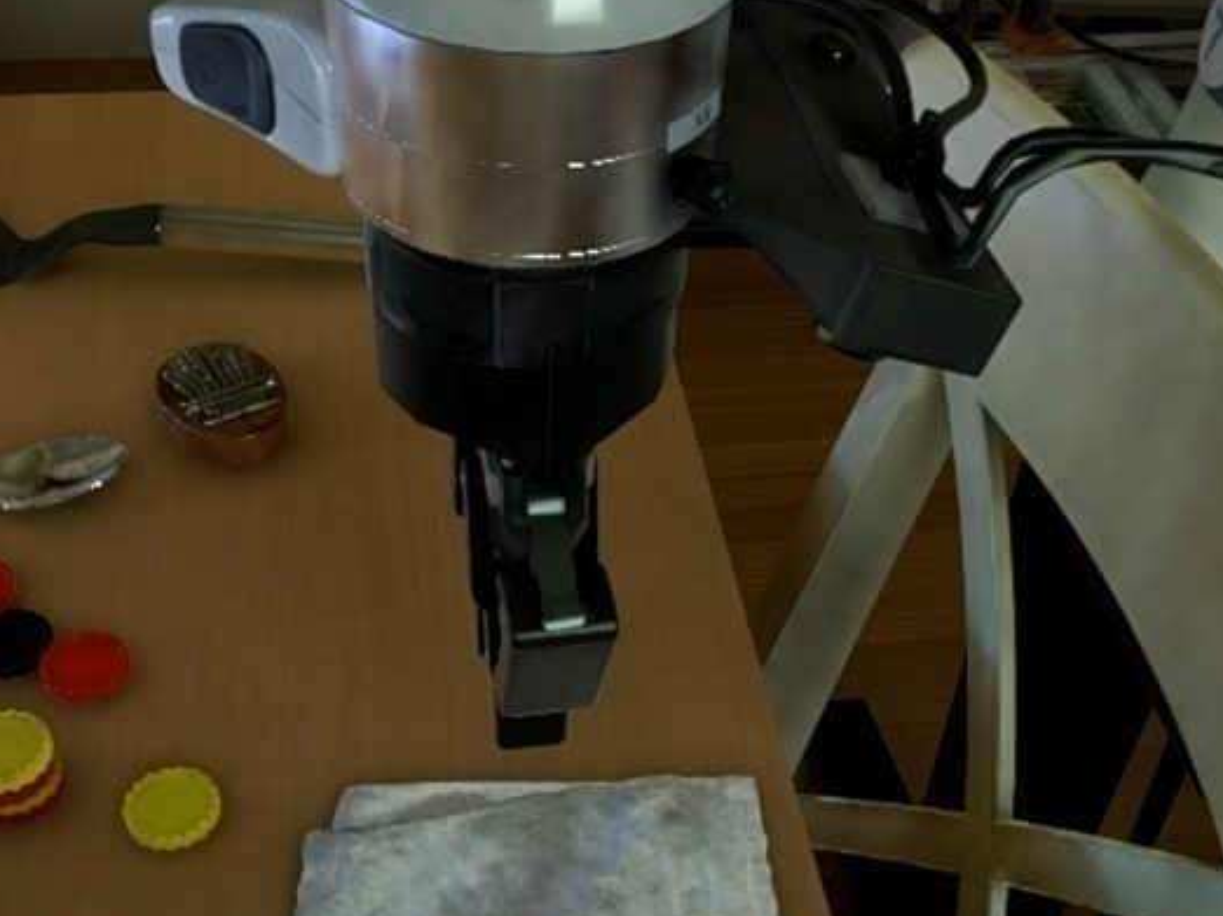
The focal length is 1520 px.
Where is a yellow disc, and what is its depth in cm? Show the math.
Location: (188, 804)
Edge pixels: (124, 818), (220, 799)
Size in the image = sqrt((220 - 124)^2 + (818 - 799)^2) = 98 px
Real size ≈ 3.2 cm
Distance = focal length * real size / size in the image = 1520 * 3.2 / 98 = 49.6 cm
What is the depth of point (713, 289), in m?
2.05
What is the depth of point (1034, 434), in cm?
55.4
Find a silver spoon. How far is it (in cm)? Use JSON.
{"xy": [24, 474], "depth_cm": 63.5}
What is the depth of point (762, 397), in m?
1.90
